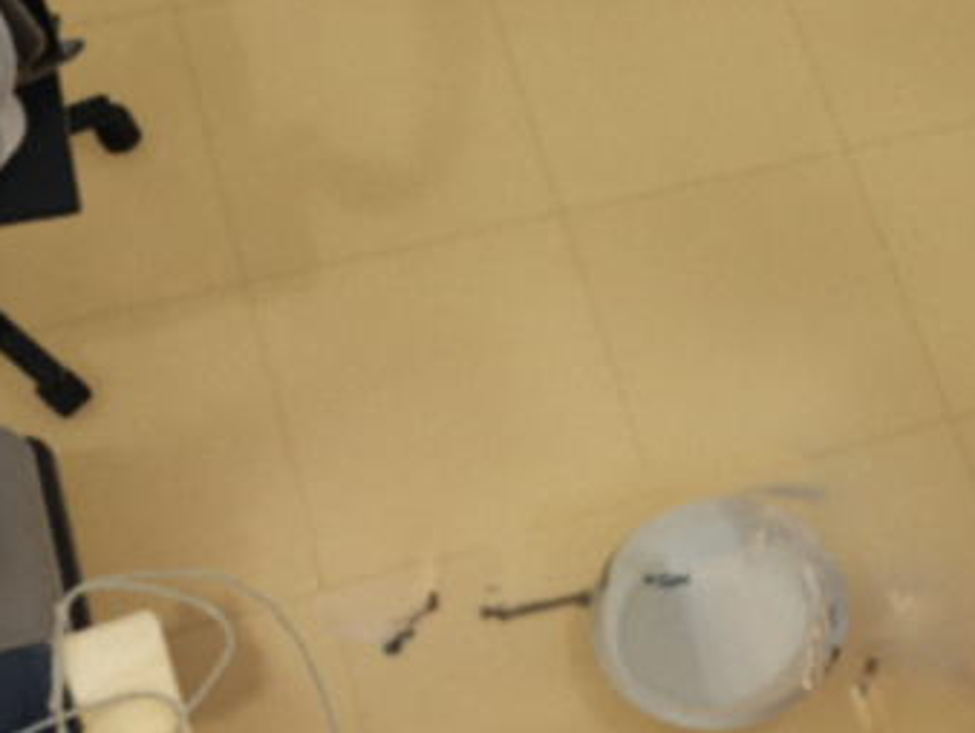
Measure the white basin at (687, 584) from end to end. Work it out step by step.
True span ~ 29.5 cm
Opposite edges: (588, 613), (847, 613)
Apparent span = 847 - 588 = 259 px
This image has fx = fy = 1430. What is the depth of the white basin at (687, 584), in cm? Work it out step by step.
Depth = focal length * true span / apparent span = 1430 * 29.5 / 259 = 162.9 cm
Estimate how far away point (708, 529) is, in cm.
167.6
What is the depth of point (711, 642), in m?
1.680
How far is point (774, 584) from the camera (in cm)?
171.3
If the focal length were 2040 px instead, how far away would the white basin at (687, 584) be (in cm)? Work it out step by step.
Depth = focal length * true span / apparent span = 2040 * 29.5 / 259 = 232.4 cm
